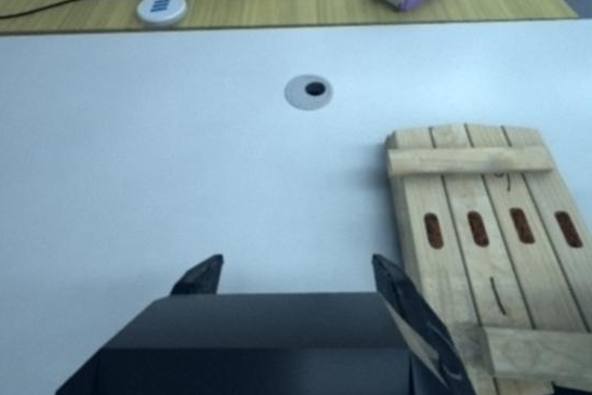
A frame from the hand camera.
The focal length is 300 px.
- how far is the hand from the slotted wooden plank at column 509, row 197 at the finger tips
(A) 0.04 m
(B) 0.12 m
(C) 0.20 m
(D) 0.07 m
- (C) 0.20 m
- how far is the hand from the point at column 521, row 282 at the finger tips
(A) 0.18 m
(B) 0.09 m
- (A) 0.18 m
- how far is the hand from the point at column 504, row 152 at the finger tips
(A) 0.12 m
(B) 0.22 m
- (B) 0.22 m
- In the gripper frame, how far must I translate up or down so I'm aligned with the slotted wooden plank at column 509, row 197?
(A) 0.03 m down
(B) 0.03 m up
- (A) 0.03 m down
